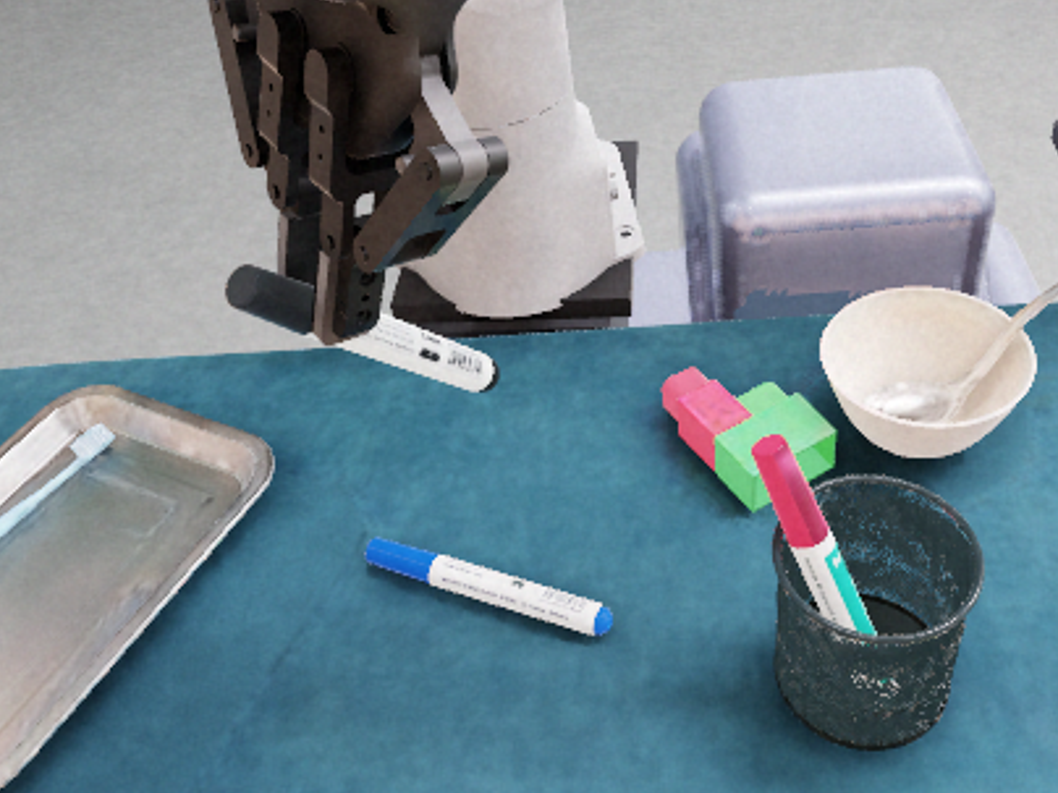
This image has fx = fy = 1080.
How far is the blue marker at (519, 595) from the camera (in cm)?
59.9
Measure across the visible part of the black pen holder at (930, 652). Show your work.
Physical size ≈ 12.9 cm
Opposite edges: (878, 476), (878, 750)
Size in the image = 750 − 476 = 274 px
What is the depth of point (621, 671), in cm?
54.8
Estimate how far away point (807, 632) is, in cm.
46.8
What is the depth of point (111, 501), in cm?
66.8
